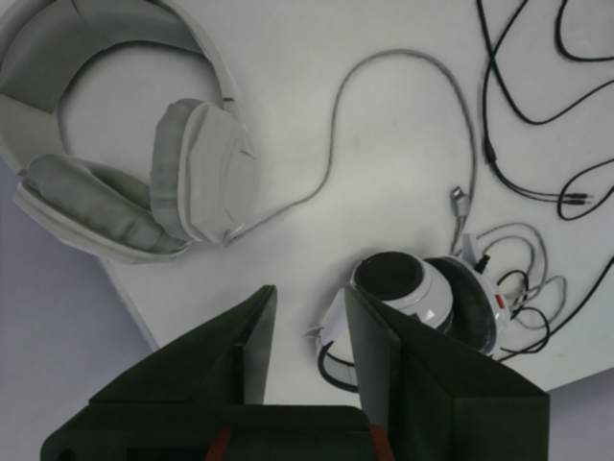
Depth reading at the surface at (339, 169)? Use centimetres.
21.6
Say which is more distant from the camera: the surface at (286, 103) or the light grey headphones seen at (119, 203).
surface at (286, 103)
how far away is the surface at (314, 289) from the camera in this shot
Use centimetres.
24.6
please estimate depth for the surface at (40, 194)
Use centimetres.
12.1
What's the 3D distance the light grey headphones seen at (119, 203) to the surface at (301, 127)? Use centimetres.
16.8
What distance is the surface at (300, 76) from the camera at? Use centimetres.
19.2
